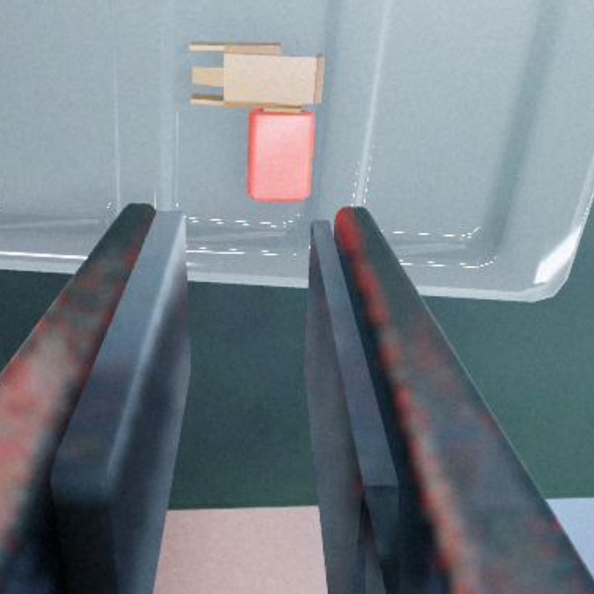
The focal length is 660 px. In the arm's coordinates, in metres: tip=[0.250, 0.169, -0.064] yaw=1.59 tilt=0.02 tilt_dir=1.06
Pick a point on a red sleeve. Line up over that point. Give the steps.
Red sleeve: pixel (273, 164)
Going straight down, the gripper lands at: (246, 262)
Error right in the picture ≈ 0.003 m
Error up in the picture ≈ 0.013 m
Picture right, in the arm's axes = (cos(yaw), sin(yaw)) = (cos(1.59), sin(1.59)) = (-0.019, 1.000)
Picture up, in the arm's axes = (-sin(yaw), cos(yaw)) = (-1.000, -0.019)
Move = error right * picture right + error up * picture up = 0.003 * (-0.019, 1.000) + 0.013 * (-1.000, -0.019) = (-0.013, 0.003) m
New position = tip + move = (0.250, 0.169) + (-0.013, 0.003) = (0.237, 0.172) m
Length of the move = sqrt((-0.013)^2 + 0.003^2) = 0.013 m
Lined up already (within 0.02 m)? 0.013 < 0.02, so yes
